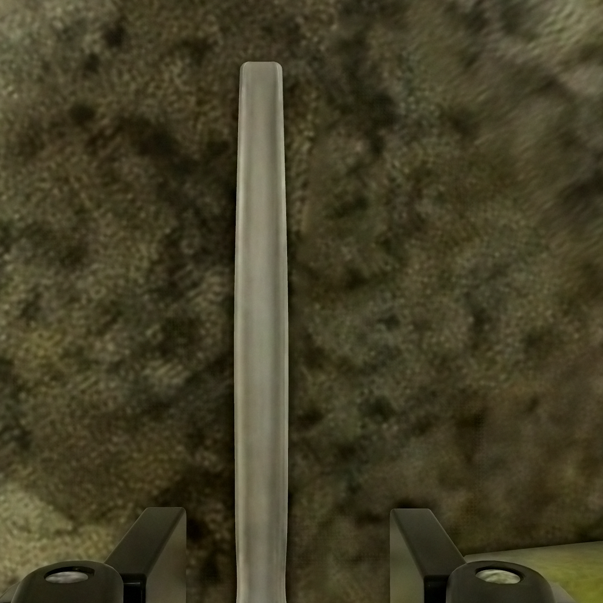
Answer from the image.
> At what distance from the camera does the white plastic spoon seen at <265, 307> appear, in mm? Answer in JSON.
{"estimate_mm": 150}
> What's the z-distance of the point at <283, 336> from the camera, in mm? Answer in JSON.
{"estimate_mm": 147}
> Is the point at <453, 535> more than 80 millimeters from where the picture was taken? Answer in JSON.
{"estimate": true}
